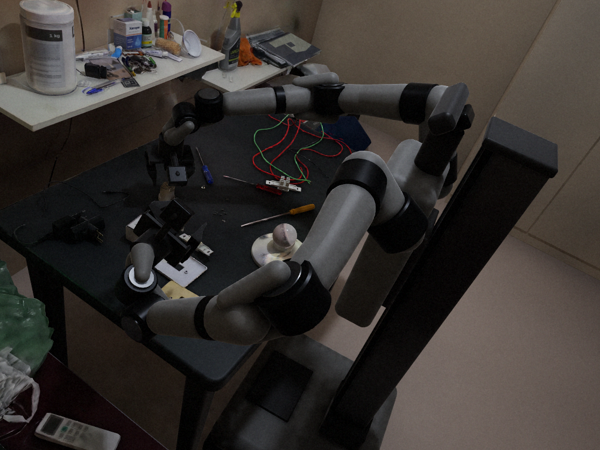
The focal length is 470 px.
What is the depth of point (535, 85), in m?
2.374
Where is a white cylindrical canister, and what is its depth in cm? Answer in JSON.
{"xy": [47, 58], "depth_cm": 123.3}
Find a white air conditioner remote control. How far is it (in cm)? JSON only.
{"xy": [55, 430], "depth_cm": 86.9}
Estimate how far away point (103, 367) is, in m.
1.591
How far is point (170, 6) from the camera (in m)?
1.714
